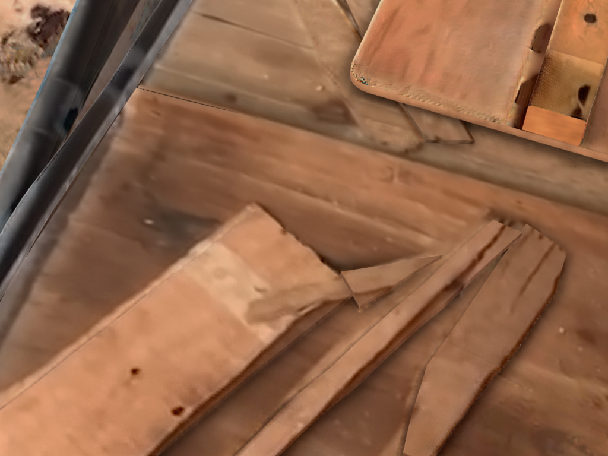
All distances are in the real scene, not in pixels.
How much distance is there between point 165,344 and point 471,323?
94 millimetres

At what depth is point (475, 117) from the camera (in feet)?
1.330

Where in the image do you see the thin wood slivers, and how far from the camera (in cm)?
(459, 357), 35.5 cm

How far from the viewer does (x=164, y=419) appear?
33.9 cm

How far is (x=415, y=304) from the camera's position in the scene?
36.4 cm

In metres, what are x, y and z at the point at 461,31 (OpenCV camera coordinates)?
(0.058, -0.072, 0.428)

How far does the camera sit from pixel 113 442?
334 millimetres

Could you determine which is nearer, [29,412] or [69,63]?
[29,412]

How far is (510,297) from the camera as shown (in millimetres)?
367

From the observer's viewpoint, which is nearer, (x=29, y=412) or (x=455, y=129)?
(x=29, y=412)

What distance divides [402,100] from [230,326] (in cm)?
10.9

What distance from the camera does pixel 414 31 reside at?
1.400ft

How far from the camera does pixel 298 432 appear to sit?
337 mm

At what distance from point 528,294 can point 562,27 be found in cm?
9.4

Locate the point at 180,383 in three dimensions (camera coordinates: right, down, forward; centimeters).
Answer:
(-3.7, 4.6, 34.6)

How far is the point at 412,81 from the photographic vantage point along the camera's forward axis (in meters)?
0.412

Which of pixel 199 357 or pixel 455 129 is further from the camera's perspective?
pixel 455 129

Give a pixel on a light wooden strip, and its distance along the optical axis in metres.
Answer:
(157, 389), 0.344 metres
